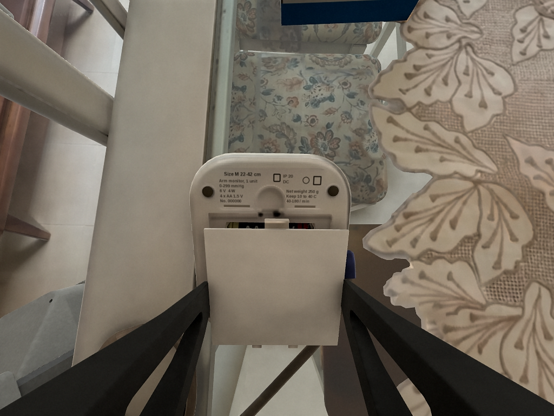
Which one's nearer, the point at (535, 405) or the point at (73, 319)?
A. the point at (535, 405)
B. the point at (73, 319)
A
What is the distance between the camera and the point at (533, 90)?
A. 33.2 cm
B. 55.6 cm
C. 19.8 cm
C
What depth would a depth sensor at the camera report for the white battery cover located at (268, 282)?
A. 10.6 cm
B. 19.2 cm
A
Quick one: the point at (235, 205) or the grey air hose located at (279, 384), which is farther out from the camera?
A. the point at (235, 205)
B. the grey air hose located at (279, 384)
B
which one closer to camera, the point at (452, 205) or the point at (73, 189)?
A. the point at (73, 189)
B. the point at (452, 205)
B
